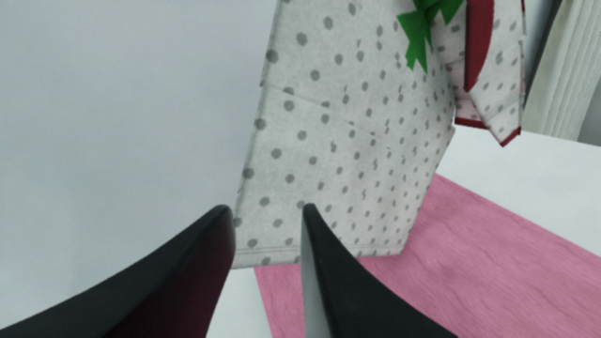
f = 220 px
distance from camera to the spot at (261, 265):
190mm.
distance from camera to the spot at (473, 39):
206mm.
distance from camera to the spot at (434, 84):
269mm.
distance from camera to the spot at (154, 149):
406mm.
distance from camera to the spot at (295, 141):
172mm.
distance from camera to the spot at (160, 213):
457mm.
